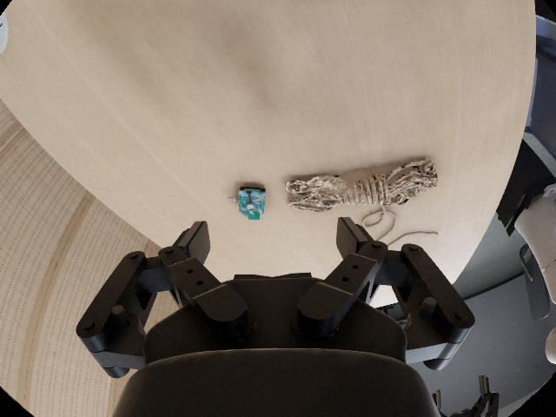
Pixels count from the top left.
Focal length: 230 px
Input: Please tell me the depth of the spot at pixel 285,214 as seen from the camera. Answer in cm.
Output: 34.9 centimetres, roughly.
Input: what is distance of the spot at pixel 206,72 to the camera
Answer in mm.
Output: I'd say 186 millimetres.
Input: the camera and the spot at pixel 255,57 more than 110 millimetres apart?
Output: yes
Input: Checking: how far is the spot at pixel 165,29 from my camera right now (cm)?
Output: Estimated at 14.7 centimetres.
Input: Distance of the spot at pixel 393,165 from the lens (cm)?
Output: Around 26.6 centimetres.
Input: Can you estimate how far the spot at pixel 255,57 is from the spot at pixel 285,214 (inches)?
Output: Roughly 8.9 inches.
